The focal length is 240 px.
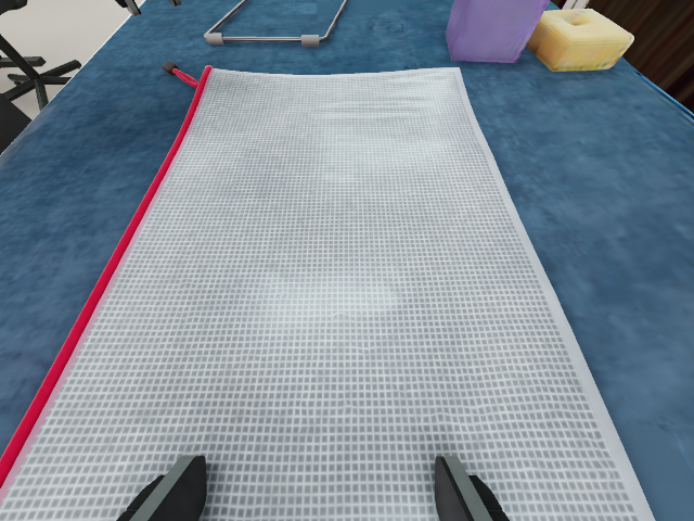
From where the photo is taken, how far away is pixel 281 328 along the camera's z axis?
121 millimetres

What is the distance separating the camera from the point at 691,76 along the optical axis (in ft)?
0.92

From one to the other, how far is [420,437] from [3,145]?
0.52m

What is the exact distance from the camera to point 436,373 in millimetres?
112

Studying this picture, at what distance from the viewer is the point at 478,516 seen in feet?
0.22

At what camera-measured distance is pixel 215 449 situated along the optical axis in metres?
0.10

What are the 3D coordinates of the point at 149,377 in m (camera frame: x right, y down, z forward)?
(-0.091, 0.054, 0.110)

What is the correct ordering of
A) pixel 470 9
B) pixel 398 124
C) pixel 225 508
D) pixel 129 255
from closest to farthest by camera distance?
pixel 225 508 < pixel 129 255 < pixel 398 124 < pixel 470 9

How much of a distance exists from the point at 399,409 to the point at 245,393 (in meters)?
0.07

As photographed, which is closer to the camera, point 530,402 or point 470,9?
point 530,402

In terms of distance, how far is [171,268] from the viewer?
13.7cm

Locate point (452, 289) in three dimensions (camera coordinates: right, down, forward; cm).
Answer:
(5.8, 1.6, 13.1)

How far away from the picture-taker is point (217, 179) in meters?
0.17

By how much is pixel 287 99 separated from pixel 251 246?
6.27 inches

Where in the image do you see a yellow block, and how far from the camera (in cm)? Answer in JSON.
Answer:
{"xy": [562, 45], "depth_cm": 24.1}

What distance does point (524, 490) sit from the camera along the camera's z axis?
92 mm

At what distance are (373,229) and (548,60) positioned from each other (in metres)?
0.30

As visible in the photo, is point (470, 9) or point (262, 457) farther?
point (470, 9)
